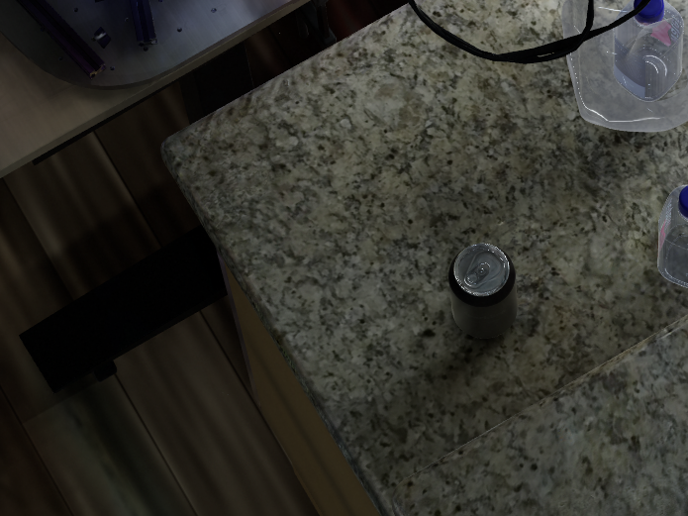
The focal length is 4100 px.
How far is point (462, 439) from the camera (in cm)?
406.8
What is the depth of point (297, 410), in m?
4.530
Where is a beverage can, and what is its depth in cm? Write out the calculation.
Pixel: (483, 295)
Edges: (450, 293), (516, 288)
Apparent size = √((516 − 450)² + (293 − 288)²) = 66 px
True size ≈ 6.5 cm
Distance from the camera = focal length × true size / apparent size = 4100 × 6.5 / 66 = 403.8 cm
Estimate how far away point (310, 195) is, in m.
4.174
